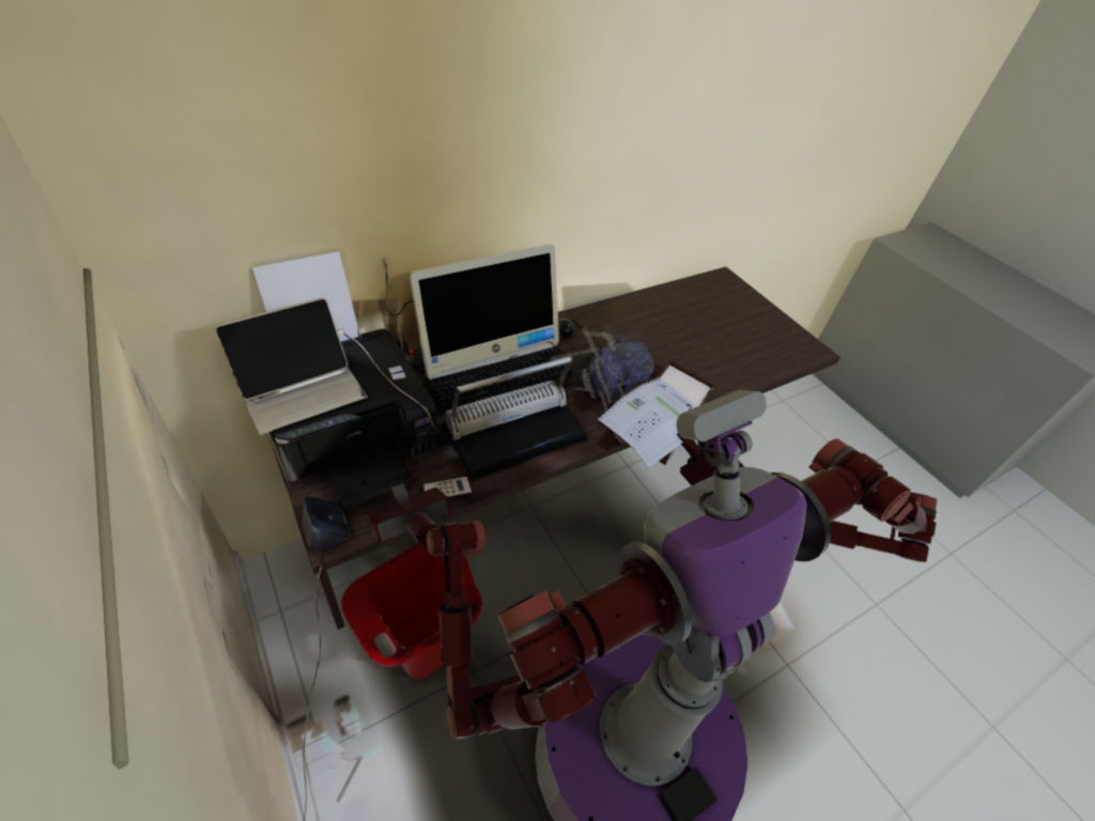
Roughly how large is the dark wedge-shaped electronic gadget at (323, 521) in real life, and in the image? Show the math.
Real size ~ 12.0 cm
Endpoints: (315, 497), (331, 546)
Size in pixels = sqrt((331 - 315)**2 + (546 - 497)**2) = 52 px
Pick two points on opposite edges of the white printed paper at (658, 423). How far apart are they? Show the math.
Real size ~ 20.5 cm
Endpoints: (626, 392), (679, 443)
Size in pixels = sqrt((679 - 626)**2 + (443 - 392)**2) = 74 px
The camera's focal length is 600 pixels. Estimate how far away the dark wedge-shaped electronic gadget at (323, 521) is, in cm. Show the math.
Distance from the camera = focal length * real size / size in pixels = 600 * 12.0 / 52 = 138.5 cm
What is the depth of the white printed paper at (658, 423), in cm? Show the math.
Distance from the camera = focal length * real size / size in pixels = 600 * 20.5 / 74 = 166.2 cm
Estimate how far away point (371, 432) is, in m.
1.500
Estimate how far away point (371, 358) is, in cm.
151.7
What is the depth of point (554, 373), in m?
1.847
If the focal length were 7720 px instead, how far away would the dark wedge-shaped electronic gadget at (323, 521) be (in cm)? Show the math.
Distance from the camera = focal length * real size / size in pixels = 7720 * 12.0 / 52 = 1781.5 cm
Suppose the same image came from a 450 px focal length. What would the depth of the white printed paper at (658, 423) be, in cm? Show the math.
Distance from the camera = focal length * real size / size in pixels = 450 * 20.5 / 74 = 124.7 cm
